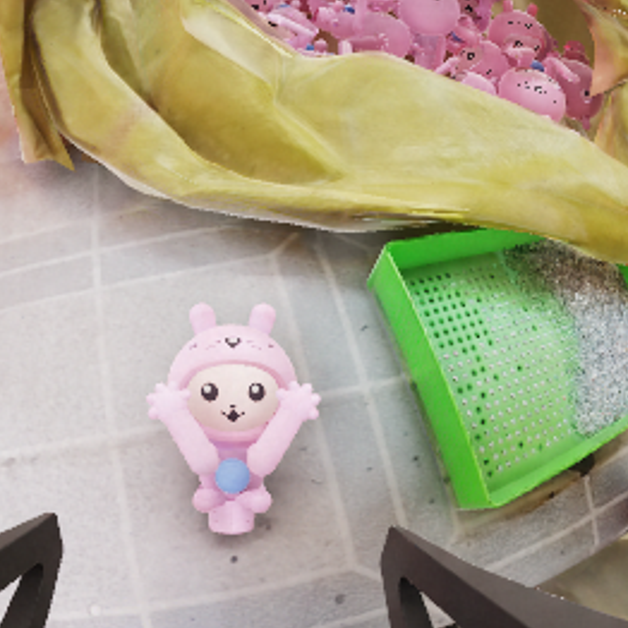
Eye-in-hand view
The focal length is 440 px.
The distance from the camera to the green tray located at <494, 420> is 23.7 centimetres.
Seen from the camera, the surface at <619, 296> lies at a depth of 29.6 centimetres.
From the lens, the surface at <370, 207> is about 22.1 centimetres away.
From the surface at <619, 296> to the green tray located at <494, 420> it is 17.1 centimetres.
